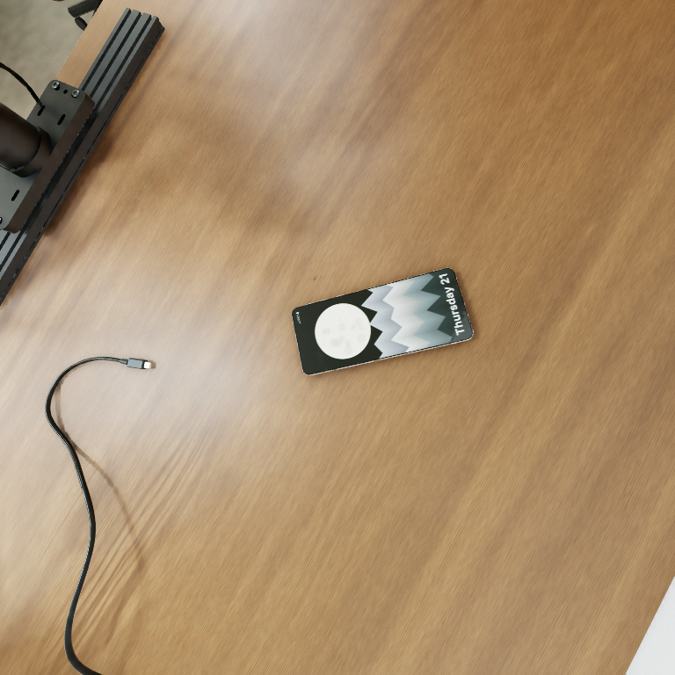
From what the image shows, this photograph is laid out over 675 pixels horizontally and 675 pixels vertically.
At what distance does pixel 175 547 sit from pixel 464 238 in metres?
0.428

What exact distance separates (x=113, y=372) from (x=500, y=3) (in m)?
0.596

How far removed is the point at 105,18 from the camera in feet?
1.111

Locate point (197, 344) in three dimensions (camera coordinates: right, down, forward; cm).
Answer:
(-15.7, 0.8, 25.6)

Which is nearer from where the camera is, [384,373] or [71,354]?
[384,373]

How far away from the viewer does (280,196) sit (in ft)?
0.855

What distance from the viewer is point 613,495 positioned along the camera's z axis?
0.184 metres

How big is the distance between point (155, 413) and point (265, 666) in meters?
0.261

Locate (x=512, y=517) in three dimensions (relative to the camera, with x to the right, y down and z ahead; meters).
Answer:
(0.149, 0.152, 0.193)

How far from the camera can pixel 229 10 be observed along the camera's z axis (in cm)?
30.4

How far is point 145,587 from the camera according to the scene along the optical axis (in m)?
0.234

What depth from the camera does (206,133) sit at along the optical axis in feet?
0.941

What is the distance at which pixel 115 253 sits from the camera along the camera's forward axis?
0.287 meters

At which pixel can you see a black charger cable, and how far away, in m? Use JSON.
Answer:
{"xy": [90, 507], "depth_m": 0.232}

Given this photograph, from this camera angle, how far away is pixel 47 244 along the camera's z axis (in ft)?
1.005

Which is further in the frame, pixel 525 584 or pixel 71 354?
pixel 71 354

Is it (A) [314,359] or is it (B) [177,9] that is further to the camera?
(B) [177,9]

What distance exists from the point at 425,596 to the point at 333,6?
63.9 cm

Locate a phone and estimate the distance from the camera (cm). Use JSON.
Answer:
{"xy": [400, 315], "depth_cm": 21.8}
